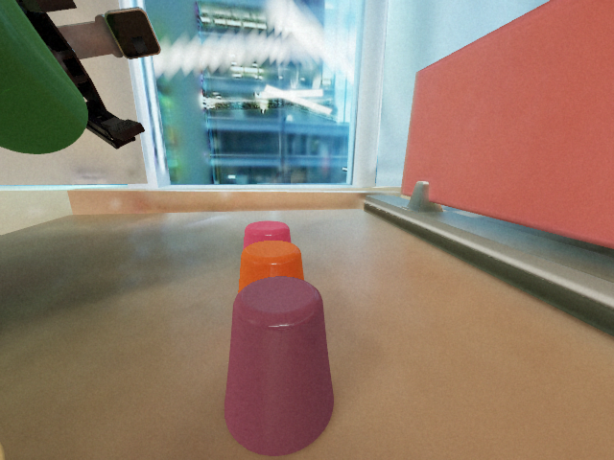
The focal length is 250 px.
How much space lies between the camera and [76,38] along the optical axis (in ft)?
0.87

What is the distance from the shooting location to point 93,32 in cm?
26.8

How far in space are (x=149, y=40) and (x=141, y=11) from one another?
2.5 centimetres

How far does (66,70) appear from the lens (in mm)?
190

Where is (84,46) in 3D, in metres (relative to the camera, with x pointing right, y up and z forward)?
(-0.243, 0.201, 0.272)

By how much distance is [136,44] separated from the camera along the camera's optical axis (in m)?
0.30

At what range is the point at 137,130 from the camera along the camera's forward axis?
200mm

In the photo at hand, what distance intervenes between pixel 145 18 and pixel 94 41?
0.202ft

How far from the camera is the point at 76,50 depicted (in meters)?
0.27

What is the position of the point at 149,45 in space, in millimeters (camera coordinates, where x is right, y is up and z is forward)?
(-182, 213, 287)

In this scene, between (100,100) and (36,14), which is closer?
(36,14)

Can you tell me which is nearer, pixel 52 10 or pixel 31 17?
pixel 52 10

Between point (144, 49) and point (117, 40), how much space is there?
0.113ft

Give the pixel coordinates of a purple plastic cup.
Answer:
[268,356]

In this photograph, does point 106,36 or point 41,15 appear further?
point 106,36

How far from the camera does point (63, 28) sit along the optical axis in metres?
0.26

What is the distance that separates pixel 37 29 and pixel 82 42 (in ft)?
0.33

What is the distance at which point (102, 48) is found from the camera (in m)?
0.28
